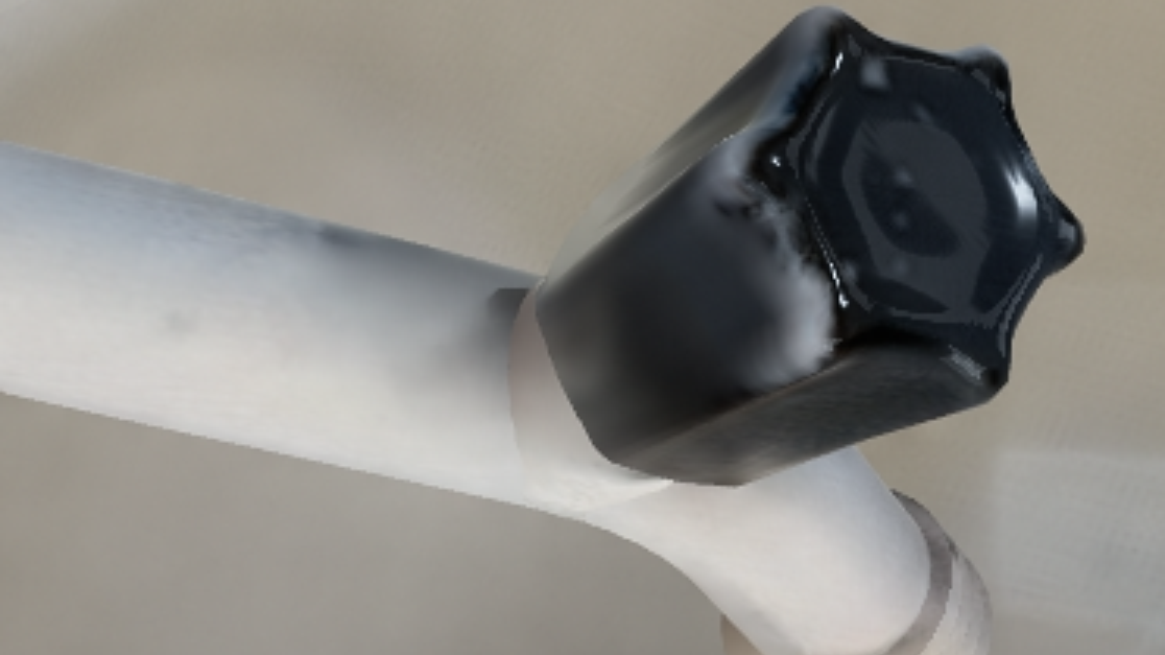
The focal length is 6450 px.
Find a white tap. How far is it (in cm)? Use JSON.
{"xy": [812, 224], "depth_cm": 44.3}
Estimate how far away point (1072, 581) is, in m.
0.820
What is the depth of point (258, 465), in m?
0.759
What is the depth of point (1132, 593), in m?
0.822
